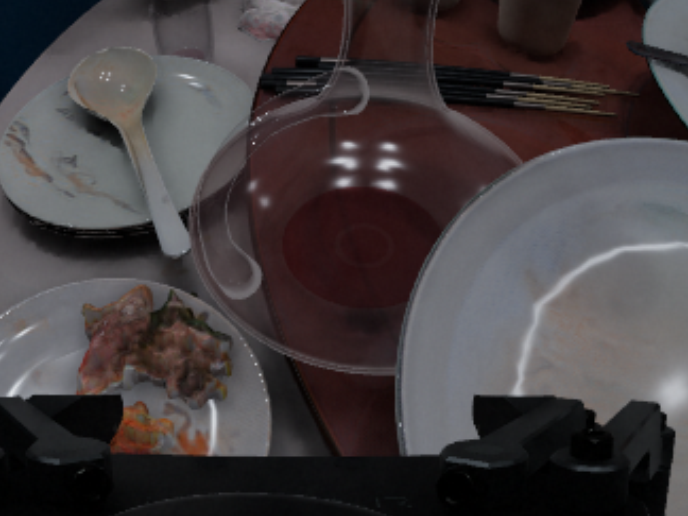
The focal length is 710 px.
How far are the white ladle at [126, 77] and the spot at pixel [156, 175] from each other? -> Approx. 0.143 meters.
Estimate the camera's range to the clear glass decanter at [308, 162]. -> Approx. 0.330 meters.
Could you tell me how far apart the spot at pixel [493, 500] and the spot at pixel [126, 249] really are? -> Approx. 0.436 meters.
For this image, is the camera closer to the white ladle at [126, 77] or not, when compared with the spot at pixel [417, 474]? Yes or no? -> No.
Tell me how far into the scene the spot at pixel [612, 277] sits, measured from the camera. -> Approx. 0.306 meters.
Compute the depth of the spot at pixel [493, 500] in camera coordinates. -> Approx. 0.078 meters.
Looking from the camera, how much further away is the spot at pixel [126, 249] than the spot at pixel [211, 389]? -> Approx. 0.087 meters.
